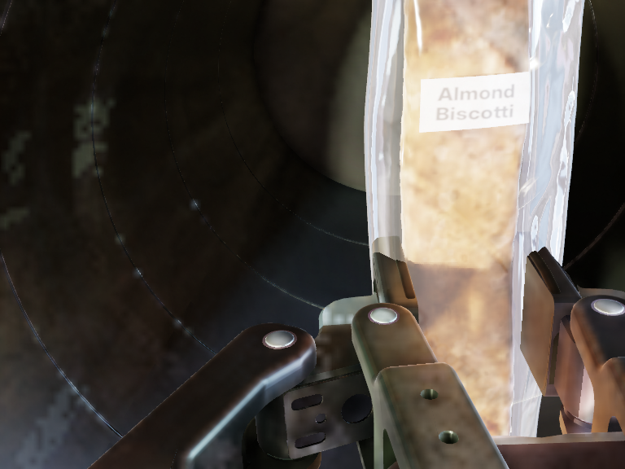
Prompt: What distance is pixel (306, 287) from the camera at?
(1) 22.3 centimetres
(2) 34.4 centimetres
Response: 2

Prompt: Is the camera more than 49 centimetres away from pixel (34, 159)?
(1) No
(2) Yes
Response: 1

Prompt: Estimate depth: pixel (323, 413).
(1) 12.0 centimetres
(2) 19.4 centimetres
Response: 1

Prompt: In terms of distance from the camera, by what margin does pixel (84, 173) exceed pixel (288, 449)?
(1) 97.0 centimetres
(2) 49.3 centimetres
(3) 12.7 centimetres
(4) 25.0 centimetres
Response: 3

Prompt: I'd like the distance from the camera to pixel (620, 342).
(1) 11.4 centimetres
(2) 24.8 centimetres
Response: 1

